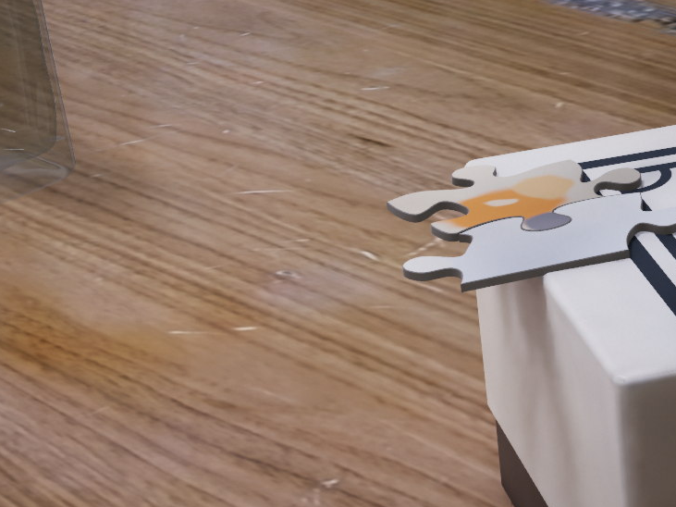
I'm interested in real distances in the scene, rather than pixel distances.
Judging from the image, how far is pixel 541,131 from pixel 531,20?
About 108 mm
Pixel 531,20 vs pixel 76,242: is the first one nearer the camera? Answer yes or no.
No
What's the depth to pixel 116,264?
About 758 mm
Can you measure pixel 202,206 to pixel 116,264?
About 44 mm
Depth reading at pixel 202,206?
About 792 mm
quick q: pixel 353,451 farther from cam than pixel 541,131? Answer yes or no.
No
